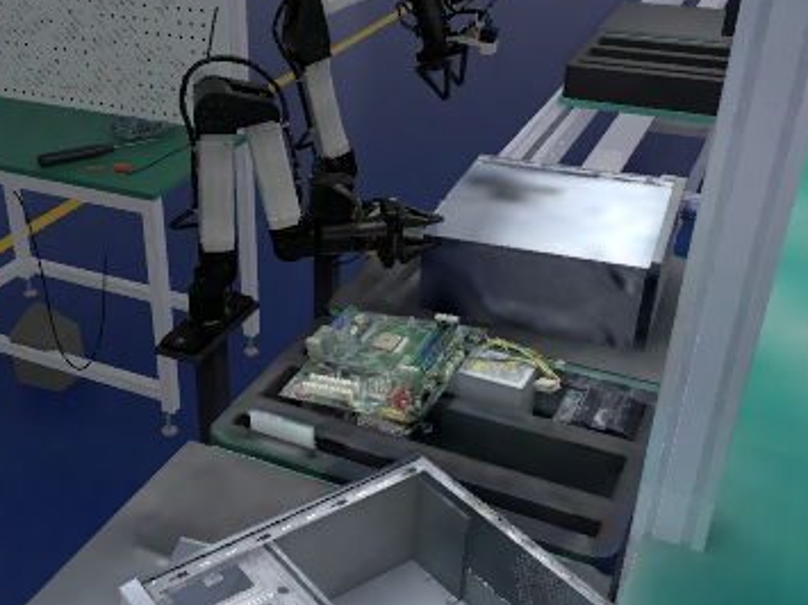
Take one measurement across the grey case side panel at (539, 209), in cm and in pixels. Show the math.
Physical size ≈ 35.3 cm
Edges: (448, 195), (659, 229)
Size in pixels = √((659 − 448)² + (229 − 195)²) = 214 px
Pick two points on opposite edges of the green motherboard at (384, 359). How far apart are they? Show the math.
Physical size ≈ 24.7 cm
Edges: (305, 343), (455, 374)
Size in pixels = √((455 − 305)² + (374 − 343)²) = 153 px
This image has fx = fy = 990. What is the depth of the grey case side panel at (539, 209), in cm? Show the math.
Distance from the camera = focal length × physical size / size in pixels = 990 × 35.3 / 214 = 163.3 cm
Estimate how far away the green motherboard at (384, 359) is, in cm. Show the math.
Distance from the camera = focal length × physical size / size in pixels = 990 × 24.7 / 153 = 159.8 cm
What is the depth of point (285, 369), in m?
1.598
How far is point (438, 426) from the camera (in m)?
1.515
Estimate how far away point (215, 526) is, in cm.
126.8
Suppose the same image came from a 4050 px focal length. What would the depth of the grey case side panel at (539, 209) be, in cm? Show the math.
Distance from the camera = focal length × physical size / size in pixels = 4050 × 35.3 / 214 = 668.1 cm
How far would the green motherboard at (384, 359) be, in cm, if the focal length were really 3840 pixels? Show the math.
Distance from the camera = focal length × physical size / size in pixels = 3840 × 24.7 / 153 = 619.9 cm
